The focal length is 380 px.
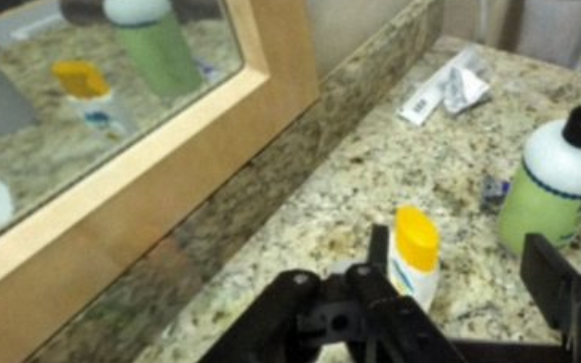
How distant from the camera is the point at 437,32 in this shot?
546 millimetres

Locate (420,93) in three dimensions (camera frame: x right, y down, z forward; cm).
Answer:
(17.6, -11.4, 46.4)

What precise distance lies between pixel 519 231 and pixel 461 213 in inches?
2.84

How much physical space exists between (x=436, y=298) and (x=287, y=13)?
26.0 cm

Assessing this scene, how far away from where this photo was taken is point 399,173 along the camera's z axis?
0.399m

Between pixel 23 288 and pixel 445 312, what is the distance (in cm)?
27.1

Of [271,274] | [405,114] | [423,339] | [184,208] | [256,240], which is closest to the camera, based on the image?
[423,339]

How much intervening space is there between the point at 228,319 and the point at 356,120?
0.841ft

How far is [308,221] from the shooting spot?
0.383 m

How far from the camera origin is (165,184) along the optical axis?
28.6 cm

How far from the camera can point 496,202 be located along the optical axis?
0.346 m

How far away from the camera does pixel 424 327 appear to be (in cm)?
8.0

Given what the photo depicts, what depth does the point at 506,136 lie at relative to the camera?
40.1 cm

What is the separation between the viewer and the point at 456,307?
0.291m

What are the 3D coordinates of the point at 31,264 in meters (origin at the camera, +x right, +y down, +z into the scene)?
(-0.124, 0.044, 0.244)

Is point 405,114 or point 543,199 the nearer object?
point 543,199

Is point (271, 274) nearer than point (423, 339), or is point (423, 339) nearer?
point (423, 339)
